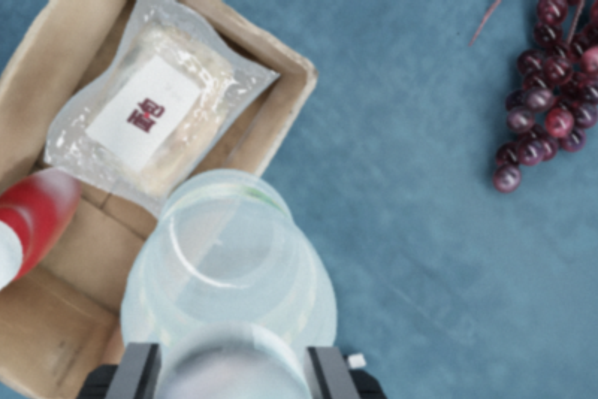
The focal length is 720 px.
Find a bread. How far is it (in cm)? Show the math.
Location: (171, 124)
Opposite edges: (101, 189), (214, 29)
Size in the image = √((214 - 101)² + (189 - 29)²) = 196 px
True size ≈ 13.6 cm
Depth = focal length × true size / size in the image = 720 × 13.6 / 196 = 50.0 cm
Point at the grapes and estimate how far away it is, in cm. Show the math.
Location: (586, 44)
Opposite edges: (521, 86), (597, 108)
Size in the image = √((597 - 521)² + (108 - 86)²) = 79 px
True size ≈ 5.3 cm
Depth = focal length × true size / size in the image = 720 × 5.3 / 79 = 48.3 cm
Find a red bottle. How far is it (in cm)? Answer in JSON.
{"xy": [47, 200], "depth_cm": 44.7}
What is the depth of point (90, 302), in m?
0.550
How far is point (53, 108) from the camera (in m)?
0.493
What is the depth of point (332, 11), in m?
0.517
